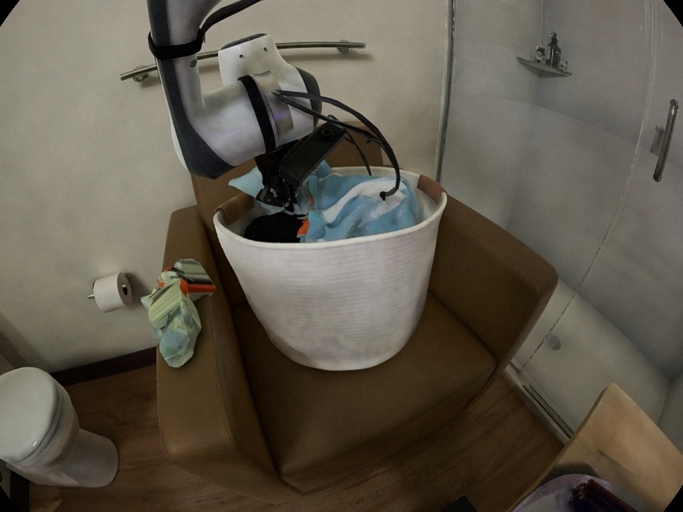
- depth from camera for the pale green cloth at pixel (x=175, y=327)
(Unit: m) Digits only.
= 0.321
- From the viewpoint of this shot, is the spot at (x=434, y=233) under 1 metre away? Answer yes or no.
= Yes
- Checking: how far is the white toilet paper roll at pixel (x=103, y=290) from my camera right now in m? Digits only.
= 0.693
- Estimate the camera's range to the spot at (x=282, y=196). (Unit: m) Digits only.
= 0.536
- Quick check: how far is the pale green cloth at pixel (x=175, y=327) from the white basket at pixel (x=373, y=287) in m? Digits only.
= 0.286
